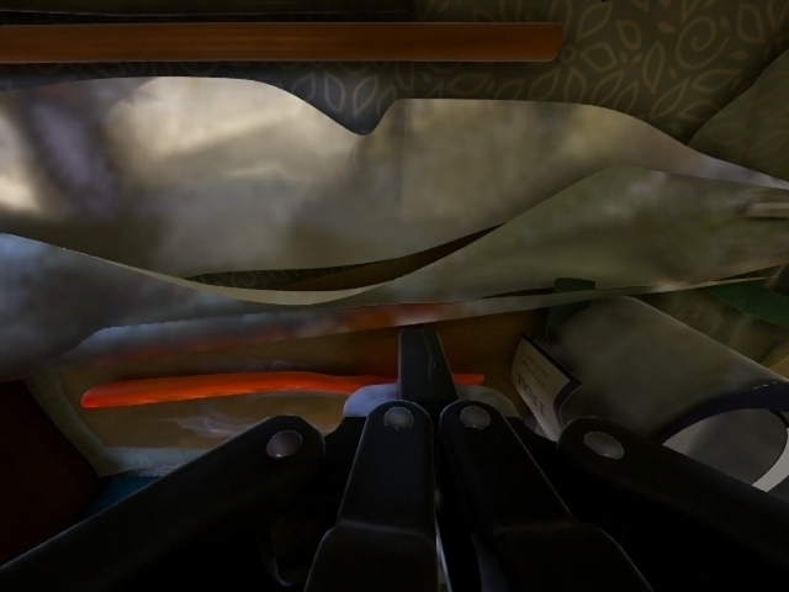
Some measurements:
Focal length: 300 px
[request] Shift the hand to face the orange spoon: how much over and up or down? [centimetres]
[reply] Left by 7 cm, down by 2 cm.
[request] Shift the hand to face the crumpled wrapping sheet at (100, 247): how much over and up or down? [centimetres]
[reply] Left by 11 cm, up by 3 cm.
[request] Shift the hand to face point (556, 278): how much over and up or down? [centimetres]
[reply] Right by 5 cm, up by 2 cm.
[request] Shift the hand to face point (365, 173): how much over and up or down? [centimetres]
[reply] Left by 2 cm, up by 6 cm.
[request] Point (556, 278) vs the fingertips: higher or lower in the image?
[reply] Higher.
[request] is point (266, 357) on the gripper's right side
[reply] No.
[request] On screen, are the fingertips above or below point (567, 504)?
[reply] Above.
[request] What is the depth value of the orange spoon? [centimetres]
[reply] 12 cm.
